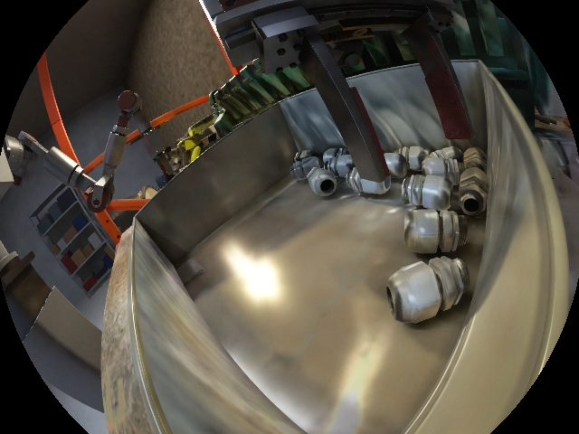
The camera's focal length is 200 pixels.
Find the distance between the gland seen at (423, 230) and the camera. (Unit: millimeters) Number only.
Answer:
109
Does the camera see the grey fitting seen at (327, 185) at a greater distance than the spot at (221, 341)?
Answer:
yes
Tell me the distance from the viewpoint to the spot at (328, 303). (Unit: millimeters) Number only.
Answer:
127
Which one is closer to the lens, the spot at (416, 215) or the spot at (267, 199), in this image?
Answer:
spot at (416, 215)
Give me the range from the camera to the spot at (245, 342). (Unit: millimeters) Number only.
Answer:
122
I'm checking: the spot at (312, 386) further than 36 mm from the camera?
Answer:
yes
